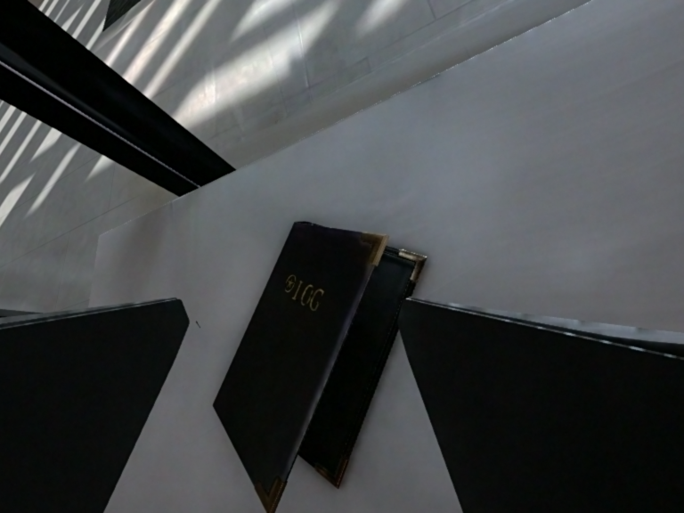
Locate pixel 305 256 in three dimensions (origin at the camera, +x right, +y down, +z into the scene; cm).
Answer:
(-4.1, 0.0, 29.5)

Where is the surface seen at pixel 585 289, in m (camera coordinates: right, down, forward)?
(0.182, 0.025, 0.251)

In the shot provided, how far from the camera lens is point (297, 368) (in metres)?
0.243

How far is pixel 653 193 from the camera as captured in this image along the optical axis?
0.255 meters

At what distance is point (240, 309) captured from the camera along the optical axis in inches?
13.99

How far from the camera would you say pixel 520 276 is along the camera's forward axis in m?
0.268

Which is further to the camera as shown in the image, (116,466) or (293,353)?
(293,353)

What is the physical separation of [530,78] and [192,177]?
461mm

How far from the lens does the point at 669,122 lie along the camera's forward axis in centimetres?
26.6

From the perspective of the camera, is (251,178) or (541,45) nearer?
(541,45)

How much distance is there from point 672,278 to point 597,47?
0.217m

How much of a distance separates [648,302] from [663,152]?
0.120 metres

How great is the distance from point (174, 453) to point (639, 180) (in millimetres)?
528

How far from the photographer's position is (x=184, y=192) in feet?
1.564

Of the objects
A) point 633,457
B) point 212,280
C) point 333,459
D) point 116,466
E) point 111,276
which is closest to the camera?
point 633,457

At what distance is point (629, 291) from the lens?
0.243 meters

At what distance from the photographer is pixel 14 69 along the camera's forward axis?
0.257 m

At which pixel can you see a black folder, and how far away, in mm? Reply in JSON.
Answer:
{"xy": [297, 405], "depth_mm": 227}
